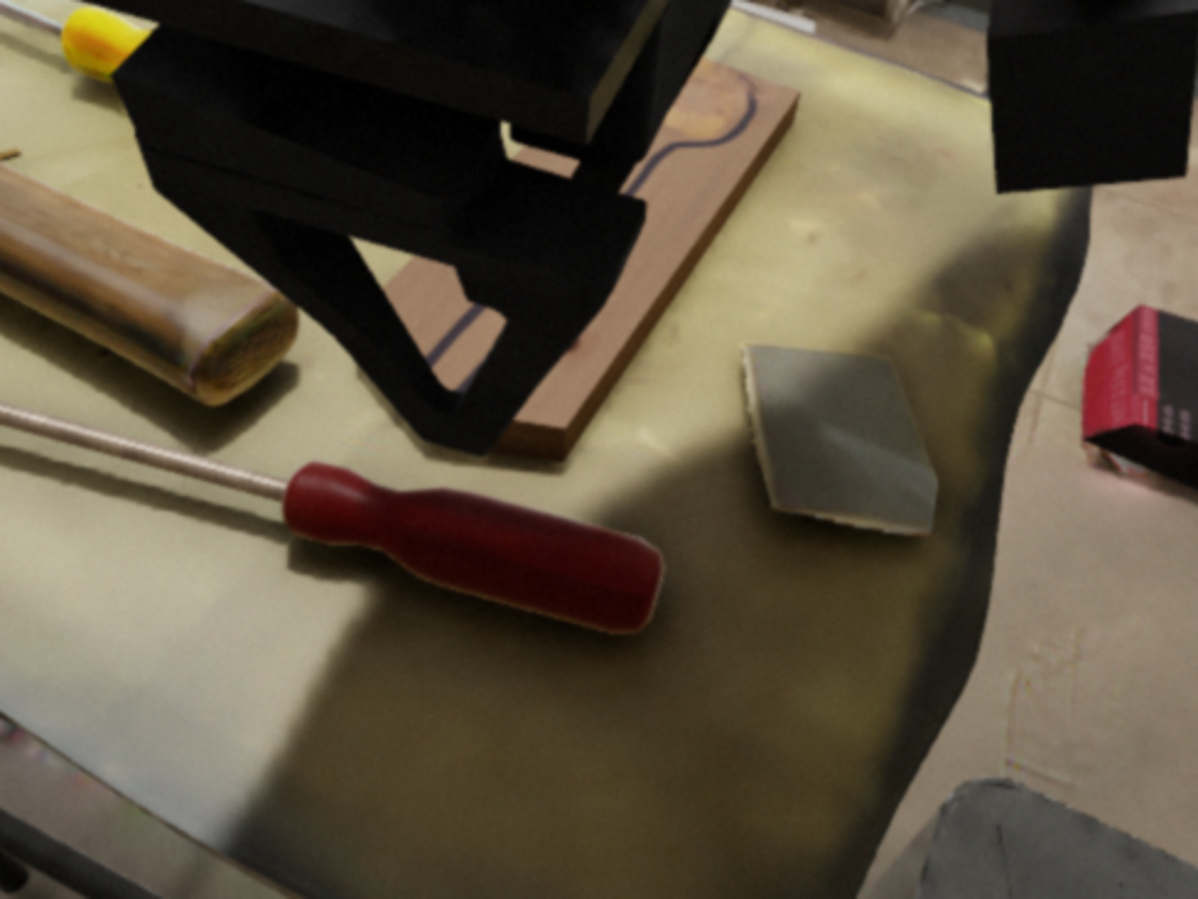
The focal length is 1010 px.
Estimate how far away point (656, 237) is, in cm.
33.6
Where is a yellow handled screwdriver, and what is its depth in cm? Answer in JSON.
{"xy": [99, 42], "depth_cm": 34.9}
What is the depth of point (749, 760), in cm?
24.3
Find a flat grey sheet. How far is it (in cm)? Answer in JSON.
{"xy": [806, 401], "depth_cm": 30.8}
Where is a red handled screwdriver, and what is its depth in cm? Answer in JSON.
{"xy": [548, 548], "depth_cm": 24.4}
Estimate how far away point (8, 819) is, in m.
0.655
